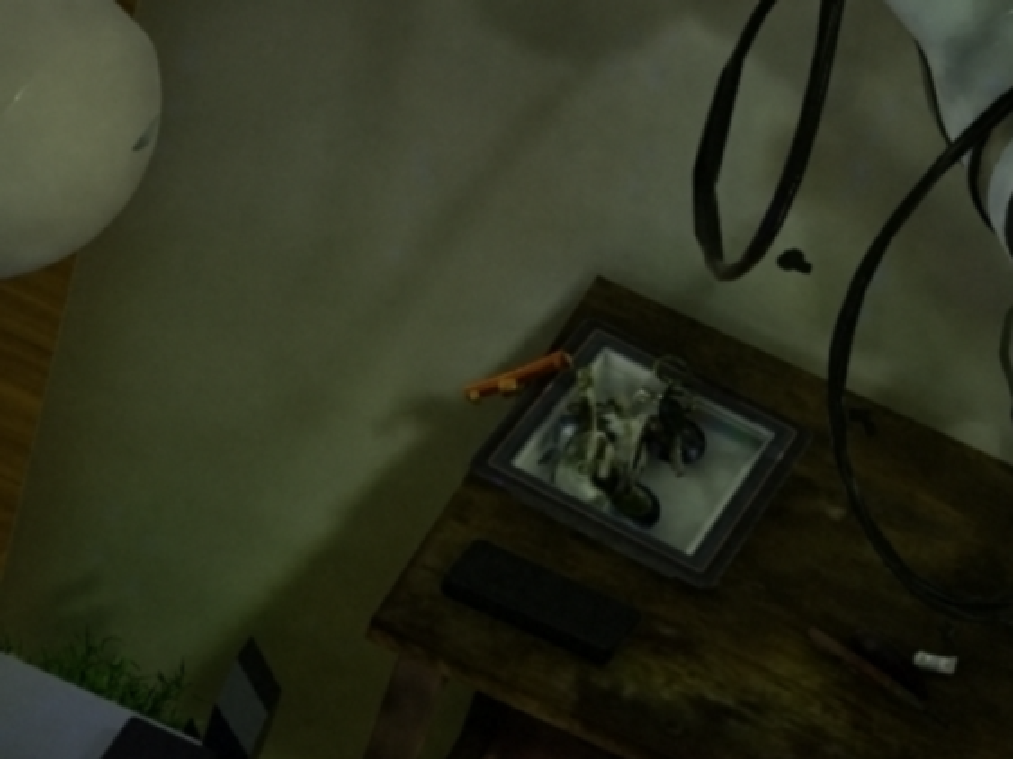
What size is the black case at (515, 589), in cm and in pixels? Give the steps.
Physical span ≈ 9.6 cm
Edges: (453, 562), (627, 640)
Span in pixels = √((627 − 453)² + (640 − 562)²) = 191 px
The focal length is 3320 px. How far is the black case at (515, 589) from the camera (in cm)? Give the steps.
Depth = focal length × physical span / span in pixels = 3320 × 9.6 / 191 = 166.9 cm
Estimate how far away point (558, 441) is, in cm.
177.5
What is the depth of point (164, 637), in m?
2.172
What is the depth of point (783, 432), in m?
1.829
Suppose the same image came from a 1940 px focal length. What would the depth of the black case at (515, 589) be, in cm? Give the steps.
Depth = focal length × physical span / span in pixels = 1940 × 9.6 / 191 = 97.5 cm
